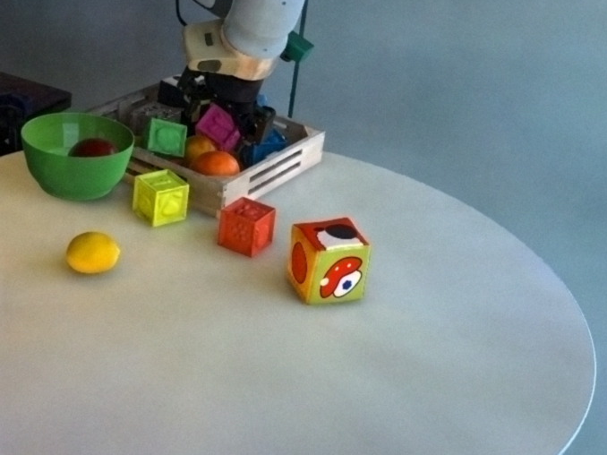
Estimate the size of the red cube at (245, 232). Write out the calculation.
Physical span ≈ 8.0 cm
Opposite edges: (243, 255), (250, 199)
Span in the image = √((250 - 243)² + (255 - 199)²) = 56 px
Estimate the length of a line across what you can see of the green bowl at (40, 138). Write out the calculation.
Physical span ≈ 13.9 cm
Opposite edges: (25, 156), (130, 156)
Span in the image = 130 - 25 = 105 px
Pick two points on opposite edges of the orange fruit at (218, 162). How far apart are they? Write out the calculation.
Physical span ≈ 6.5 cm
Opposite edges: (190, 164), (237, 162)
Span in the image = √((237 - 190)² + (164 - 162)²) = 47 px
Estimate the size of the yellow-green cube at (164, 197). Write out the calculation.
Physical span ≈ 7.4 cm
Opposite edges: (133, 195), (186, 200)
Span in the image = √((186 - 133)² + (200 - 195)²) = 53 px
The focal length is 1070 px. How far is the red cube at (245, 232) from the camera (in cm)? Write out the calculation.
Distance = focal length · physical span / span in the image = 1070 · 8.0 / 56 = 152.9 cm
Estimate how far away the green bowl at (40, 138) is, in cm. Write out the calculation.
Distance = focal length · physical span / span in the image = 1070 · 13.9 / 105 = 141.6 cm
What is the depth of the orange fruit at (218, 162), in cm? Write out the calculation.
Distance = focal length · physical span / span in the image = 1070 · 6.5 / 47 = 148.0 cm
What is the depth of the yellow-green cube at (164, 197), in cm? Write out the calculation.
Distance = focal length · physical span / span in the image = 1070 · 7.4 / 53 = 149.4 cm
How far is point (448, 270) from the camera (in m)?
1.47
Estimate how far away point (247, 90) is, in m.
1.47
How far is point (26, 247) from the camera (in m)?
1.35
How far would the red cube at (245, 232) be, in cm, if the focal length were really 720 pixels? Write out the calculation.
Distance = focal length · physical span / span in the image = 720 · 8.0 / 56 = 102.9 cm
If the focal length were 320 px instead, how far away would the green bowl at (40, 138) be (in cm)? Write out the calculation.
Distance = focal length · physical span / span in the image = 320 · 13.9 / 105 = 42.4 cm
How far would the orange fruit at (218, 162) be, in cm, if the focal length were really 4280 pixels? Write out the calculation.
Distance = focal length · physical span / span in the image = 4280 · 6.5 / 47 = 591.9 cm
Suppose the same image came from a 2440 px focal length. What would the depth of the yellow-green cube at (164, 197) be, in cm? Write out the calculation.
Distance = focal length · physical span / span in the image = 2440 · 7.4 / 53 = 340.7 cm
